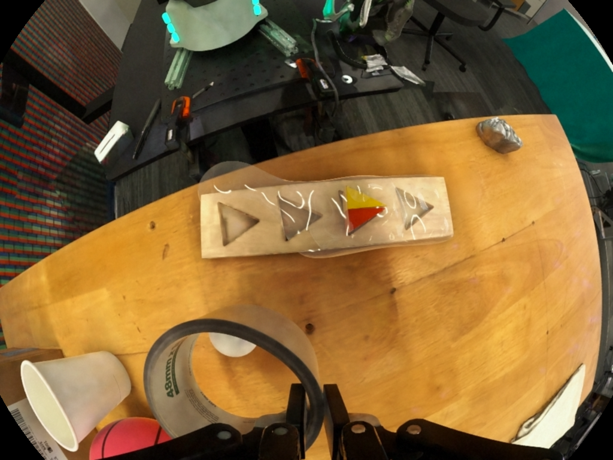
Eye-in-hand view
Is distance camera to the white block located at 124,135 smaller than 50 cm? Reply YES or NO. YES
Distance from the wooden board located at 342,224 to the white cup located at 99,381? 26.5 cm
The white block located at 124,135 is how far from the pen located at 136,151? 4.5 cm
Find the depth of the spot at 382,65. 34.4 cm
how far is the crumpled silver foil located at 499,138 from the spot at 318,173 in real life 20.4 cm
